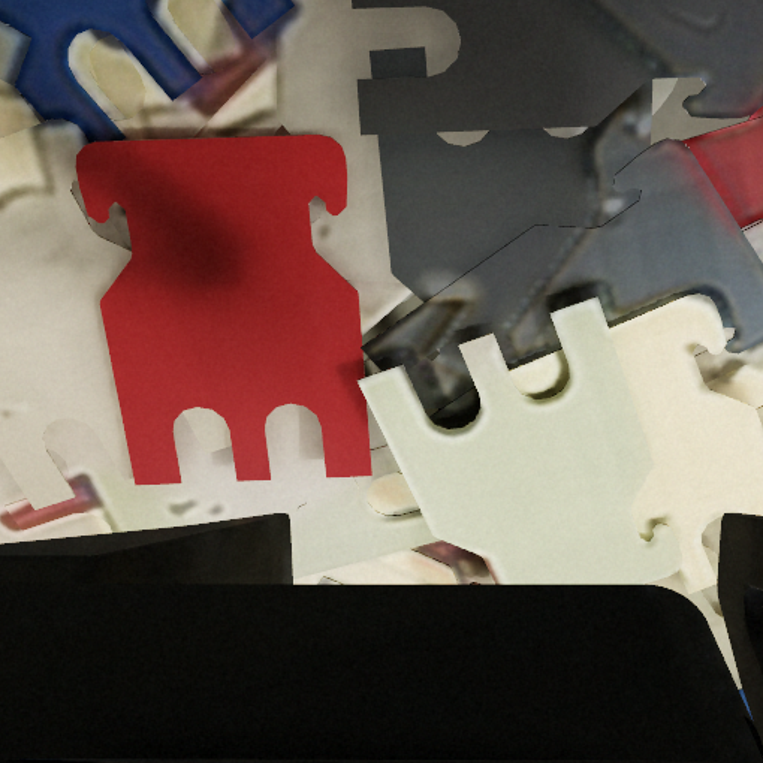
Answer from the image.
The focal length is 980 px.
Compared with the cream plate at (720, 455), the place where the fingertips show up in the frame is lower.
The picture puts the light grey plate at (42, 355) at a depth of 21.5 cm.
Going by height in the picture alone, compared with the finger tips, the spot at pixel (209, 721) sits lower.
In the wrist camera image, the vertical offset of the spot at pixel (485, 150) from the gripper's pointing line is 6.1 cm up.
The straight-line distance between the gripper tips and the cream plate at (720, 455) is 9.0 cm.
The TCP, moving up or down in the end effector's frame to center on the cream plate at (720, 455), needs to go 1.1 cm down.
